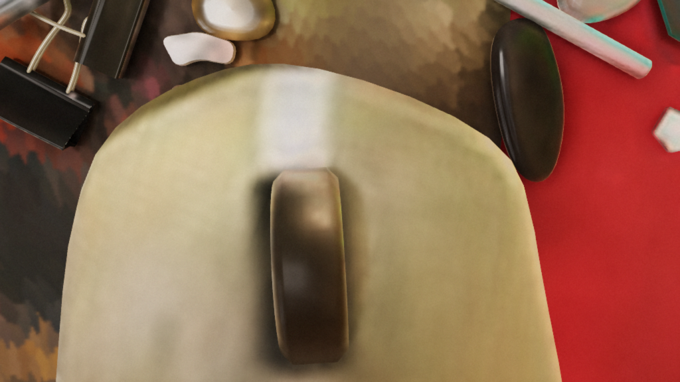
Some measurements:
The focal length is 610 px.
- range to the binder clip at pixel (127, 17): 193 millimeters.
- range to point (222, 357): 61 millimeters.
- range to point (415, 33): 210 millimeters.
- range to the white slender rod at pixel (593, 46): 205 millimeters.
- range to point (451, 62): 212 millimeters.
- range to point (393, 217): 65 millimeters.
